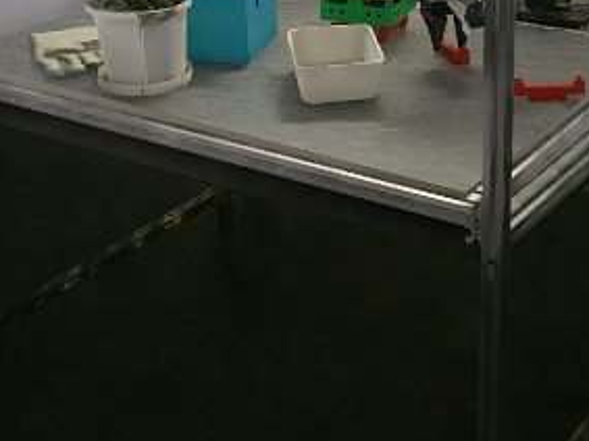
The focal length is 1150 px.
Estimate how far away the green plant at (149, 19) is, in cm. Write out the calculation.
Physical span ≈ 14.9 cm
Edge pixels: (93, 19), (184, 19)
Span in the image = 184 - 93 = 91 px
Depth = focal length · physical span / span in the image = 1150 · 14.9 / 91 = 188.3 cm
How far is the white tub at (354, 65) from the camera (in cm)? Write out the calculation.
Physical span ≈ 15.1 cm
Edge pixels: (295, 67), (384, 59)
Span in the image = √((384 - 295)² + (67 - 59)²) = 89 px
Depth = focal length · physical span / span in the image = 1150 · 15.1 / 89 = 195.1 cm
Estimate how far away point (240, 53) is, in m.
2.032
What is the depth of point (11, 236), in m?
3.097
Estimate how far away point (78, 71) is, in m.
2.004
